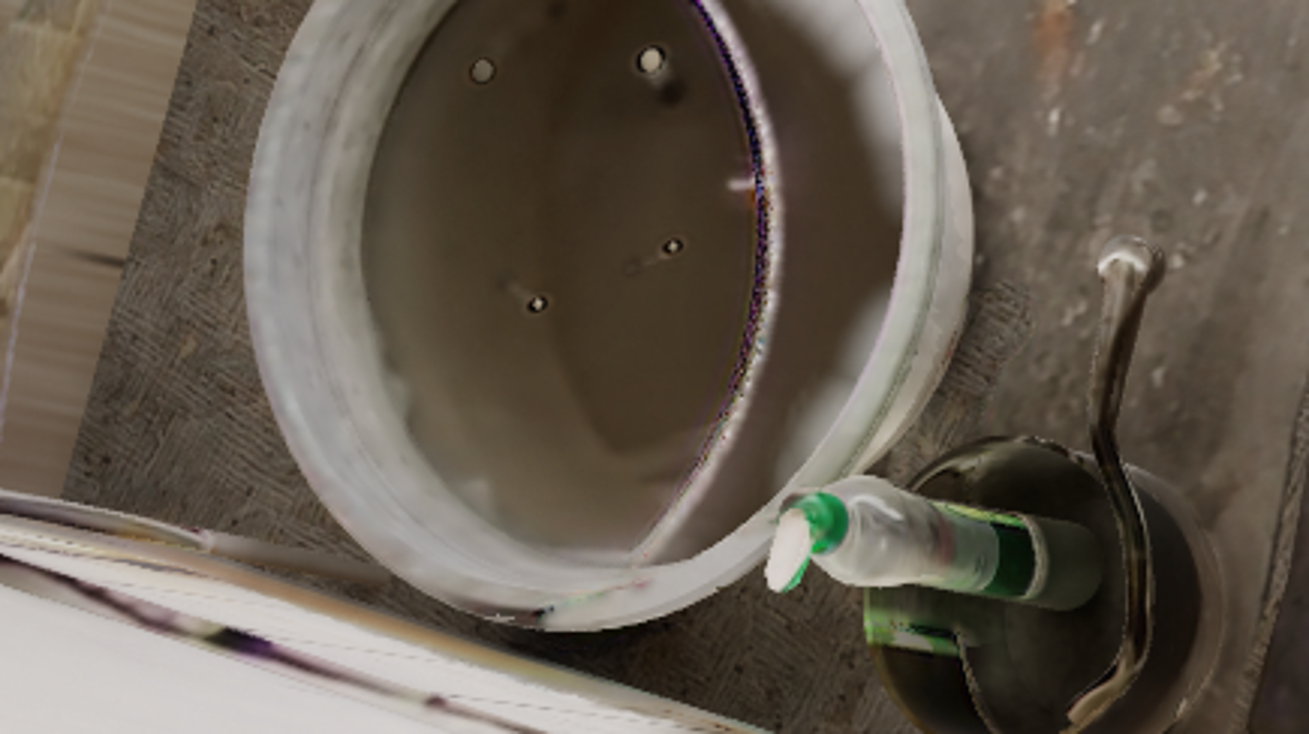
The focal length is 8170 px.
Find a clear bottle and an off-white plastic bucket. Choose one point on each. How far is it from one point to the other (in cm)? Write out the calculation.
Clear bottle: pixel (1012, 570), depth: about 447.3 cm
Off-white plastic bucket: pixel (600, 115), depth: about 465.0 cm
Difference in the image plane: about 33.6 cm
Depth difference = 465.0 - 447.3 = 17.7 cm
Straight-line distance = sqrt(difference in the image plane^2 + depth difference^2) = sqrt(33.6^2 + 17.7^2) = 38.0 cm
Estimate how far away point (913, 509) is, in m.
4.371
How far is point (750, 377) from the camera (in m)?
4.570
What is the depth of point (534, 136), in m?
4.668
